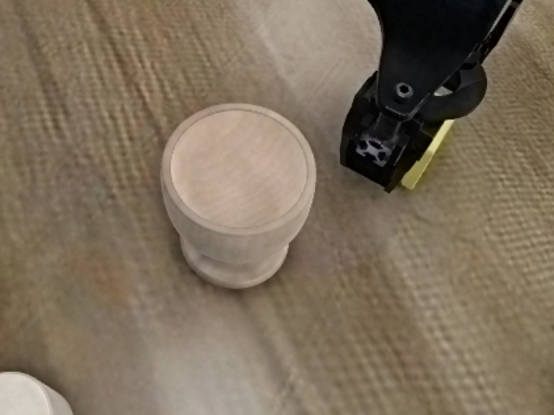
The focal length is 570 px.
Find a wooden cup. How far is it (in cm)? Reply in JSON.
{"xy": [246, 188], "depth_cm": 20.7}
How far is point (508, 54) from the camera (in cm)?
28.2
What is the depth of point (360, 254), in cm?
22.7
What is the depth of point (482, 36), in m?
0.17
